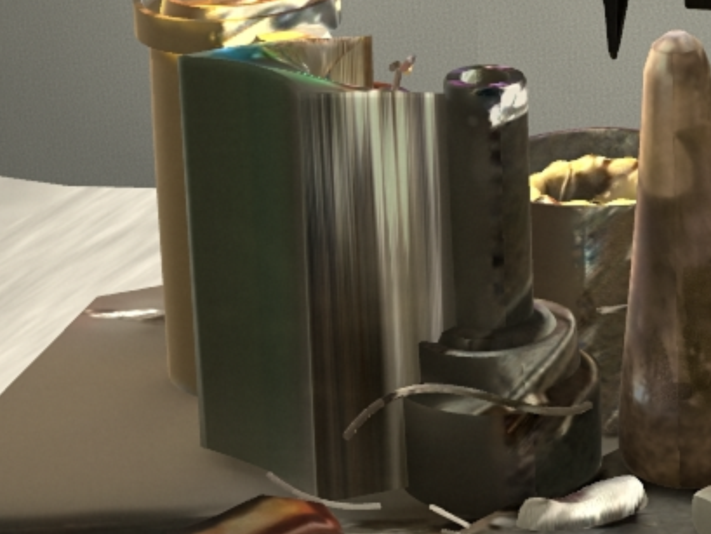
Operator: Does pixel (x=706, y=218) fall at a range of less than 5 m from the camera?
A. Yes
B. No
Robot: A
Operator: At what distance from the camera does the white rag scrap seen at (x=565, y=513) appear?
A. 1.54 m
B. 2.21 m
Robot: B
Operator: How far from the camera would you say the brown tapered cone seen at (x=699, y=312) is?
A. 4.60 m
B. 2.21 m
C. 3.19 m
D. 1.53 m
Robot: B
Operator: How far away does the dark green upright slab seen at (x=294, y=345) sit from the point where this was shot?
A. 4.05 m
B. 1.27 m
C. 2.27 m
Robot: C
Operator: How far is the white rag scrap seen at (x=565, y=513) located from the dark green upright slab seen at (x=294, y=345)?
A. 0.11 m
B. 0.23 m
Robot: B
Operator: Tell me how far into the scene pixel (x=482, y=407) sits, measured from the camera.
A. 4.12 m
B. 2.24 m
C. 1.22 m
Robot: B
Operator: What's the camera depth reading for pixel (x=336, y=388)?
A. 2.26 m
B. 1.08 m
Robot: A
